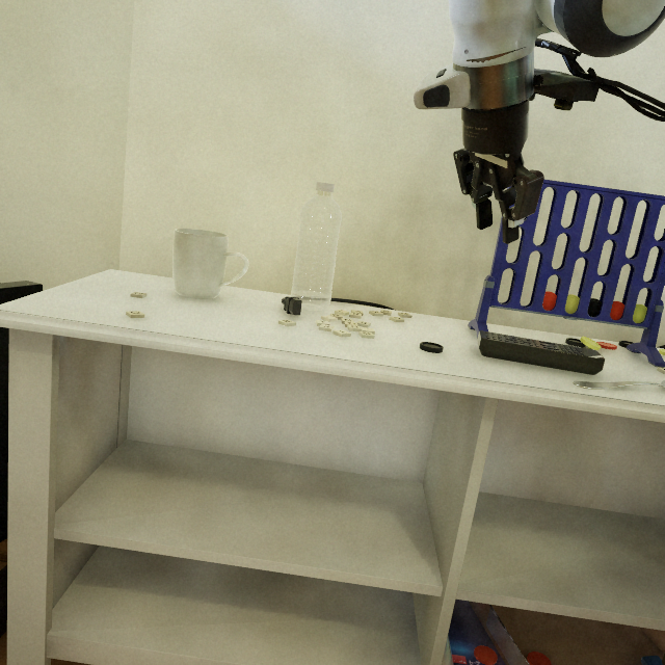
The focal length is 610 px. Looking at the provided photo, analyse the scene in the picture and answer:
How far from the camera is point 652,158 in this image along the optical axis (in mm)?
1024

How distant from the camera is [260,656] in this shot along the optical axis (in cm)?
87.2

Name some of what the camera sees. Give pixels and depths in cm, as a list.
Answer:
- cup (195, 247): 89.4 cm
- black remote control (505, 348): 80.2 cm
- clear plastic water bottle (318, 234): 91.8 cm
- spoon (603, 386): 74.5 cm

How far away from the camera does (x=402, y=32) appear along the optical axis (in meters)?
1.01

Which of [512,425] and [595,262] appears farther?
[512,425]

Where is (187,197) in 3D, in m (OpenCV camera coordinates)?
(-0.266, -0.247, 1.111)

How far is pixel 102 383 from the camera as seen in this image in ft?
3.20

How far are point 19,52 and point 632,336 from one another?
1.21 m

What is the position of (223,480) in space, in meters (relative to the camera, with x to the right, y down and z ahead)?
(-0.183, 0.250, 1.021)

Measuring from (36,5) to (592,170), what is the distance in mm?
1006

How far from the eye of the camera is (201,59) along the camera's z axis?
1052 millimetres

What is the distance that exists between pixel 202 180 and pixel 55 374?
19.00 inches

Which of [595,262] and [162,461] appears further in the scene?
[162,461]

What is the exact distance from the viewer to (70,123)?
109.9 centimetres

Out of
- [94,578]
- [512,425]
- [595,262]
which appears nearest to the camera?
[595,262]

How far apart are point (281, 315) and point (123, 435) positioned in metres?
0.43

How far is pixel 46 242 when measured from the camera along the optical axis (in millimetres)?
1156

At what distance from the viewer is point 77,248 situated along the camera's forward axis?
1154 mm
